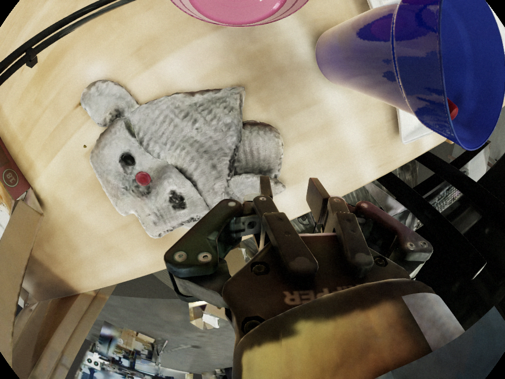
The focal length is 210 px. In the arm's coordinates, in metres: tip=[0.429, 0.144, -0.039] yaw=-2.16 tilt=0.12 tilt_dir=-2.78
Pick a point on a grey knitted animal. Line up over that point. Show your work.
Grey knitted animal: pixel (163, 157)
Going straight down, the gripper lands at: (274, 162)
Error right in the image ≈ -0.114 m
Error up in the image ≈ 0.009 m
Image right, in the arm's axes = (cos(yaw), sin(yaw)) = (cos(-2.16), sin(-2.16)) = (-0.556, -0.831)
Image up, in the arm's axes = (-sin(yaw), cos(yaw)) = (0.831, -0.556)
Move = error right × image right + error up × image up = -0.114 × (-0.556, -0.831) + 0.009 × (0.831, -0.556) = (0.071, 0.090) m
Target = tip + move = (0.429, 0.144) + (0.071, 0.090) = (0.500, 0.234) m
Length of the move = √(0.071² + 0.090²) = 0.115 m
Lined up to begin with (within 0.02 m)? 0.115 ≥ 0.02, so no
